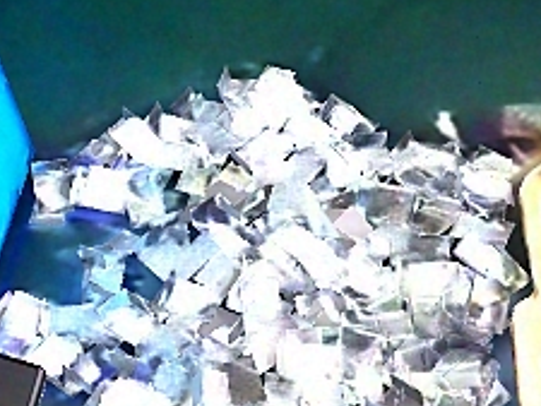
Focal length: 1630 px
How far away from the viewer does the spot at pixel (472, 183) sit? I need it in millimetres.
874 mm
Can you estimate how far the spot at pixel (275, 178) is from the spot at pixel (280, 181)? I need it in millimetres.
3 mm
is the spot at pixel (280, 181) closer than 500 mm to the camera
Reply YES or NO.
NO
